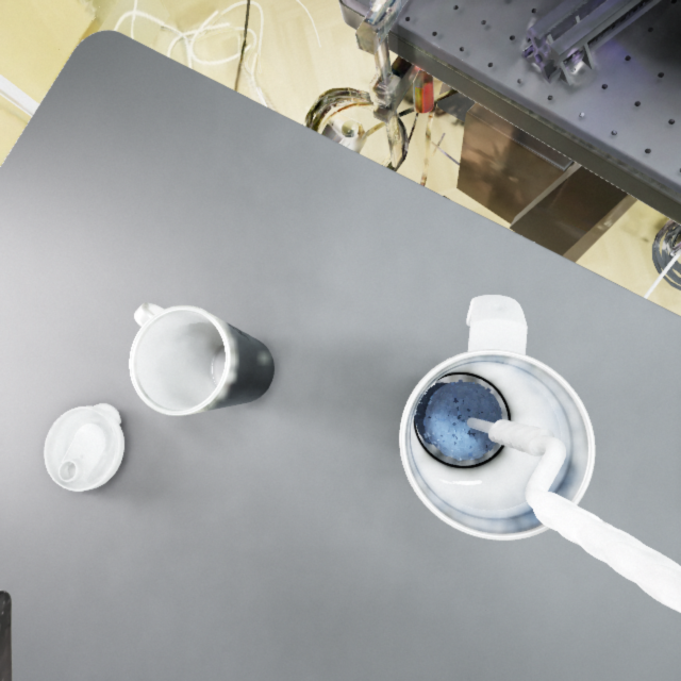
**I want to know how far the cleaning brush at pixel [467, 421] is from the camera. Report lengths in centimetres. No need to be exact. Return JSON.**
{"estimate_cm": 34}

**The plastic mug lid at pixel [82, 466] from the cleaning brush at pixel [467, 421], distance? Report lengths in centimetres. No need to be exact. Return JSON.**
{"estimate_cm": 40}

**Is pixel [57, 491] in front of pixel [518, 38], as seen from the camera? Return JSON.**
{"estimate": false}

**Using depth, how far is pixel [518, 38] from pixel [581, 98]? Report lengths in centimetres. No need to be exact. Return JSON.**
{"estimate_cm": 8}

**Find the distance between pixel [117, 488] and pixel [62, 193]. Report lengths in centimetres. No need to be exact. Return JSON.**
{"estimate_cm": 35}

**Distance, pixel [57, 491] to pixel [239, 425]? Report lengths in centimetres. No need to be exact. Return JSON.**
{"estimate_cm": 22}

